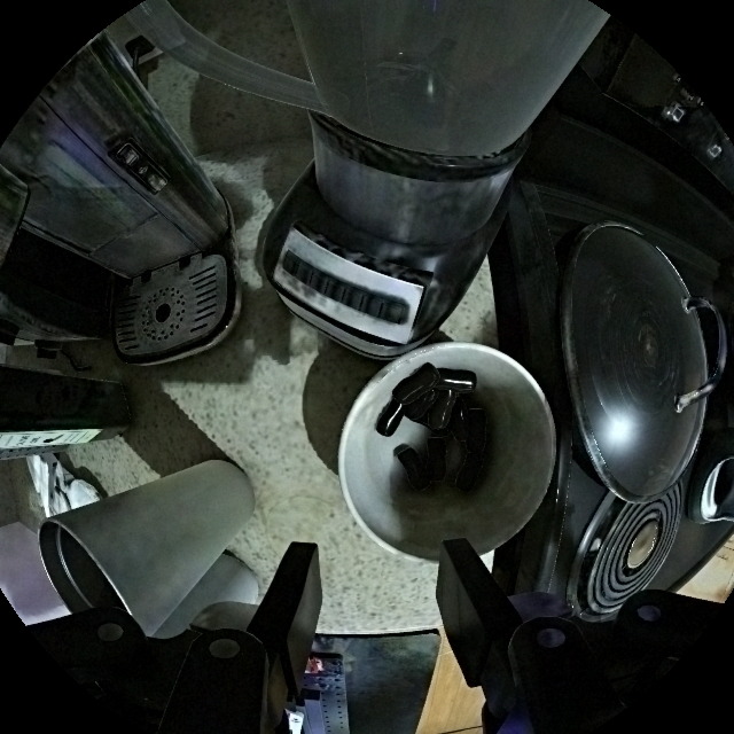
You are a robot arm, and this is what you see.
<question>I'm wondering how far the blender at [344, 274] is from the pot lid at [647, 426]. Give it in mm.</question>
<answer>About 278 mm.</answer>
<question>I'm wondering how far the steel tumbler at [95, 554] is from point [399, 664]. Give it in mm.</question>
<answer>About 469 mm.</answer>
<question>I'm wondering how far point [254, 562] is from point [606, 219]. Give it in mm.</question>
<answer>About 534 mm.</answer>
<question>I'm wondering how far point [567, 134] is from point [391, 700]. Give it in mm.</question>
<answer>About 791 mm.</answer>
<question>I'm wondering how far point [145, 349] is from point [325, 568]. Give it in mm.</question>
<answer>About 285 mm.</answer>
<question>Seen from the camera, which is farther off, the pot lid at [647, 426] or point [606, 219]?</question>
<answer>Point [606, 219].</answer>
